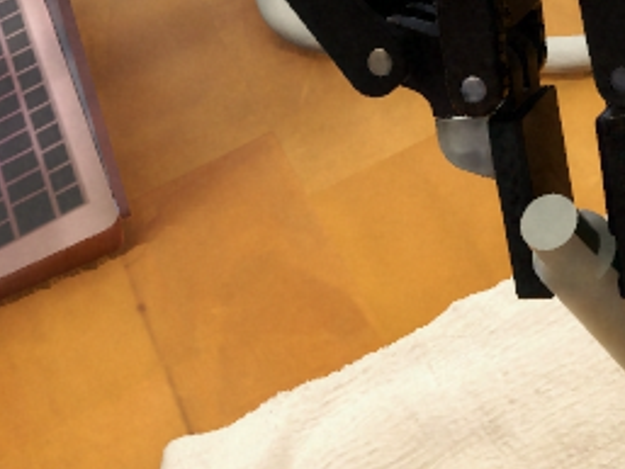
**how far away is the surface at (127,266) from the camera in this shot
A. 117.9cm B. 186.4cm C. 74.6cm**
A. 117.9cm

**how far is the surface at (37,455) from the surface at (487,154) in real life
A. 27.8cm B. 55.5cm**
B. 55.5cm

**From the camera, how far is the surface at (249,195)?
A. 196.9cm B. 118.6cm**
B. 118.6cm

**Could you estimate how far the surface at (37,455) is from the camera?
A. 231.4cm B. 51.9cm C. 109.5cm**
C. 109.5cm

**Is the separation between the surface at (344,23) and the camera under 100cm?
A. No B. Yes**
B. Yes

